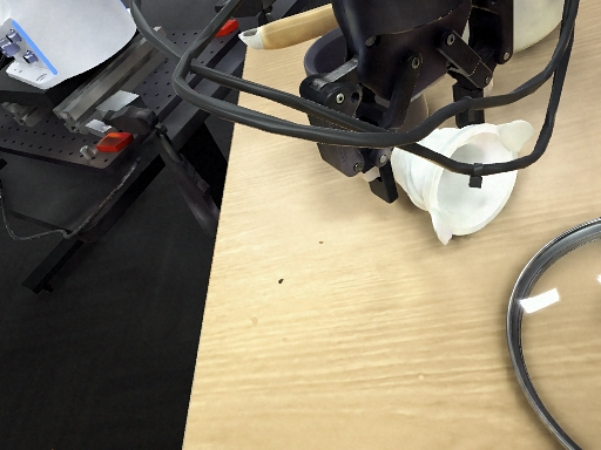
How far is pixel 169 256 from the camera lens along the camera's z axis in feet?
5.056

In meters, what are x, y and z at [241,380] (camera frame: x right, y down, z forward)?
(-0.039, 0.102, 0.311)

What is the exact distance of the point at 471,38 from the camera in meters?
0.315

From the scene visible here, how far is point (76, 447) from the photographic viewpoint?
3.902 feet

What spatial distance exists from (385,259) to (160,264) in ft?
4.272

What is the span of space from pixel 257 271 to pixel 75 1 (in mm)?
456

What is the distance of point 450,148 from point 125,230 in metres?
1.591

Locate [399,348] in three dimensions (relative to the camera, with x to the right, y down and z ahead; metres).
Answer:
(0.060, 0.075, 0.290)

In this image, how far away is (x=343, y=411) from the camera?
276 millimetres

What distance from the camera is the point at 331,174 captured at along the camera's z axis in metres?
0.414

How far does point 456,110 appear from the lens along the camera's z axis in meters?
0.182

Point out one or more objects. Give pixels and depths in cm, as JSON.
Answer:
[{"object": "white saucepan", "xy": [321, 20], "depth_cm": 43.1}]

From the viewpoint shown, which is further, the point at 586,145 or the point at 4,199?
the point at 4,199

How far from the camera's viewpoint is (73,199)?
570mm

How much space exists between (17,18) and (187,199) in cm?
29.8

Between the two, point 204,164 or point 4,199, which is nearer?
point 4,199

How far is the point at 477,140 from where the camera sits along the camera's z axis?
307 millimetres

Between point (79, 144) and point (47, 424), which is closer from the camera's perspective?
point (79, 144)
